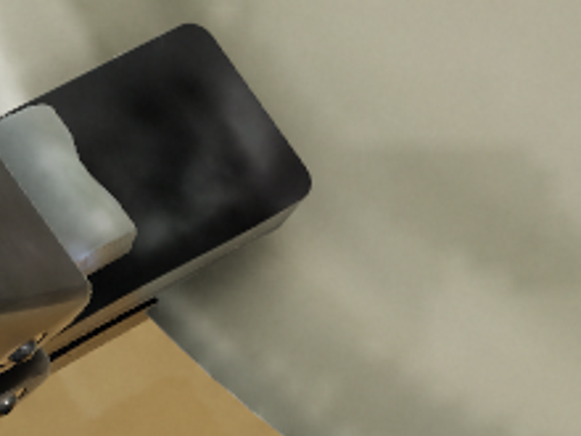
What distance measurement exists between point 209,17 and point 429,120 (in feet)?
0.087

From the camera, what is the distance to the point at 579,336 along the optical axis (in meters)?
0.348

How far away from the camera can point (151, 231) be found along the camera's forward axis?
315mm

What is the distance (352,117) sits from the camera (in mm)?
352

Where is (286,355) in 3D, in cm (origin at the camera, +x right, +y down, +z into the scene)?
(0.0, 1.4, 32.4)

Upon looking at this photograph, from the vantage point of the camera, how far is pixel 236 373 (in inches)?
12.72

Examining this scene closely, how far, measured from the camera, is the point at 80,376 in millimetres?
447

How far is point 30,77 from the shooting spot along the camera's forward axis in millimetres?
327

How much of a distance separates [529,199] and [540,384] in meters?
0.026

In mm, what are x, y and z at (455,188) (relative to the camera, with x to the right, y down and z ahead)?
(18, -3, 352)

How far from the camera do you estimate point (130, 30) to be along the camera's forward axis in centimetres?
33.6

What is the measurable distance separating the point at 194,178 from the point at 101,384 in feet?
0.428

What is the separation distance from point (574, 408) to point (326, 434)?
0.029 metres

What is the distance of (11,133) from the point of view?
29.9 cm

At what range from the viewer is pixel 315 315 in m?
0.326

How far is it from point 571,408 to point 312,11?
0.054m

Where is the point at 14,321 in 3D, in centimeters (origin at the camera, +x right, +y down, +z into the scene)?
(-2.3, 0.8, 26.9)
